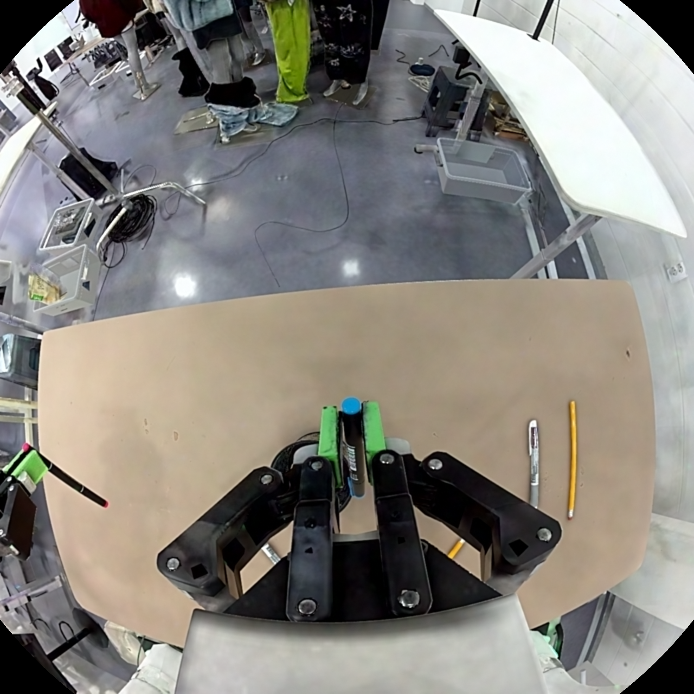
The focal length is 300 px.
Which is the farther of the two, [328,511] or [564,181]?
[564,181]

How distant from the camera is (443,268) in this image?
136.9 cm

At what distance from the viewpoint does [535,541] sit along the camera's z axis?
65 mm

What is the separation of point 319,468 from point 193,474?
0.343m

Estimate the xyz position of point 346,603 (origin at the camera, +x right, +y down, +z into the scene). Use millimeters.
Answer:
(0, 69, 61)

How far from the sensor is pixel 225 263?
4.563 feet

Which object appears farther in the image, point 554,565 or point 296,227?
point 296,227

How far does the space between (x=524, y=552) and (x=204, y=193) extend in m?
1.930

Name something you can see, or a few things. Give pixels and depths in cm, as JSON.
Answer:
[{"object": "box", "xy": [497, 164], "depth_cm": 145.8}, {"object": "dark pen", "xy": [348, 415], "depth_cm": 14.0}, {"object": "black pen", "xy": [54, 470], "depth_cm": 17.9}]

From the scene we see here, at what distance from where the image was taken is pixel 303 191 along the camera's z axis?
146.7 centimetres

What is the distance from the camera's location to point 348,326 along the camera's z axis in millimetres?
394

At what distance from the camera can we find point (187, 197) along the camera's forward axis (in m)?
1.488

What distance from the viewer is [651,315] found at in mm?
999

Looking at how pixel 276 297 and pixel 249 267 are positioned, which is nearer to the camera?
pixel 276 297

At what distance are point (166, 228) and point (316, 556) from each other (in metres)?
1.873

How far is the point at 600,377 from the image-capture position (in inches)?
14.76

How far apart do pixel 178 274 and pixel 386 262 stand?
1061 mm

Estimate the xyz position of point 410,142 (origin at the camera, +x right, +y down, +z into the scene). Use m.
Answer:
(0.389, -1.246, 1.541)
